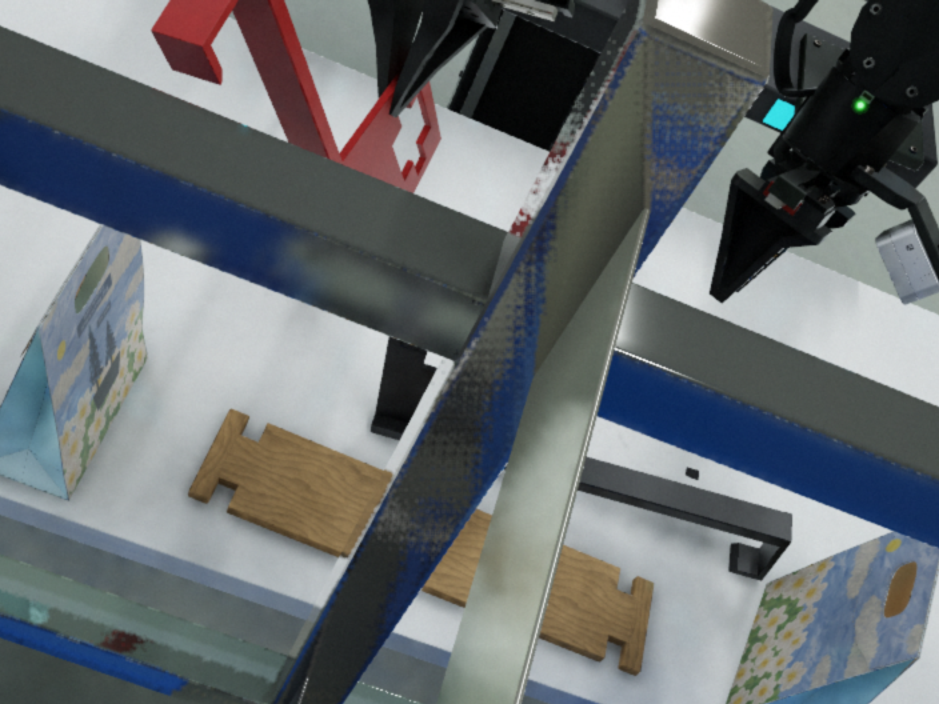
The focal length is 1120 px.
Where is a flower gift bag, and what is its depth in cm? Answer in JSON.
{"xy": [64, 408], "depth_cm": 61.3}
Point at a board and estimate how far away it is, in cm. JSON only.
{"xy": [276, 468], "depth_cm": 71.7}
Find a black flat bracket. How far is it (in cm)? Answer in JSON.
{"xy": [630, 486], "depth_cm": 76.6}
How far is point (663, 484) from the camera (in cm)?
77.1
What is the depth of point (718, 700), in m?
0.738
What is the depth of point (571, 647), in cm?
71.7
